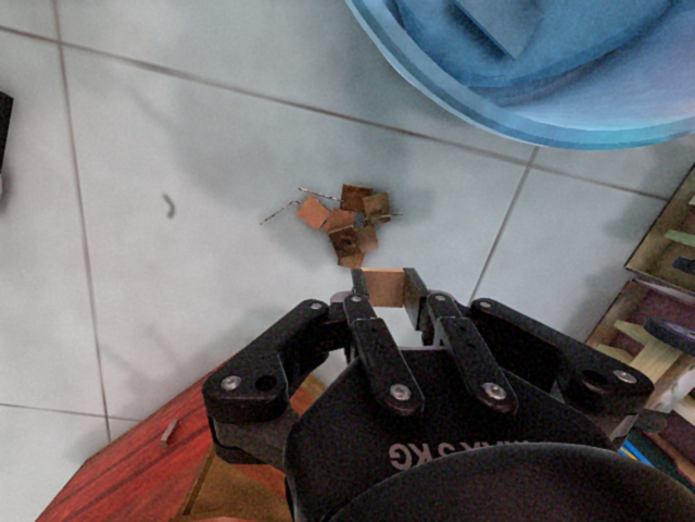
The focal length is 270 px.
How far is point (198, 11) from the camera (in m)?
0.207
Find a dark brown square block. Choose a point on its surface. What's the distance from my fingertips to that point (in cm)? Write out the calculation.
Where the fingertips would meet: pixel (381, 283), depth ≈ 17.2 cm
Dark brown square block: pixel (343, 249), depth ≈ 26.3 cm
Ahead = object depth - fingertip depth = 26.3 - 17.2 = 9.1 cm
Right of the fingertips ≈ -2.5 cm
Down from the fingertips ≈ -2.5 cm
Straight-line distance = √(ahead² + right² + down²) = √(9.1² + (-2.5)² + (-2.5)²) = 9.8 cm
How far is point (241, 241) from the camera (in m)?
0.274
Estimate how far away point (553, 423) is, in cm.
7.1
